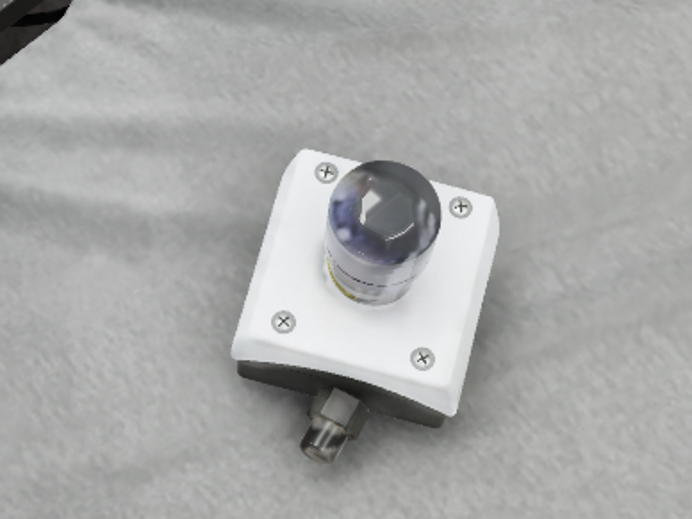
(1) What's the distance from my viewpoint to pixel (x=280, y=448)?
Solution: 58.6 cm
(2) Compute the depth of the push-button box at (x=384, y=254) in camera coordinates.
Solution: 50.5 cm
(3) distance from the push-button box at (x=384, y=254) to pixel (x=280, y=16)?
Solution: 17.8 cm
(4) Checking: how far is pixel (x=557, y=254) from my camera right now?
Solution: 62.1 cm
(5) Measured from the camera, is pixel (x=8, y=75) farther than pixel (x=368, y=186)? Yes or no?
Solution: yes
